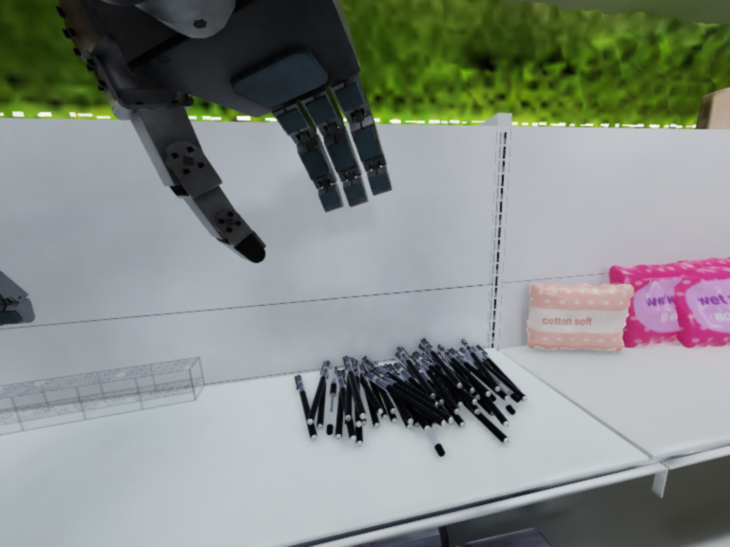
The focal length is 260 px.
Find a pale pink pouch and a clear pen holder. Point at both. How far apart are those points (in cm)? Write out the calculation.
Pale pink pouch: pixel (583, 312), depth ≈ 48.8 cm
Clear pen holder: pixel (63, 401), depth ≈ 37.7 cm
Difference in the image plane ≈ 86.6 cm
Depth difference = 48.8 - 37.7 = 11.1 cm
Total distance = √(difference in the image plane² + depth difference²) = √(86.6² + 11.1²) = 87.3 cm
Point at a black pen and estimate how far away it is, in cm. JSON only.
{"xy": [313, 432], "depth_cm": 33.4}
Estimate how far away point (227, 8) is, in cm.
10.4
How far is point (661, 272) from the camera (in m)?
0.532
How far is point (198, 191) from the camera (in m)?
0.170
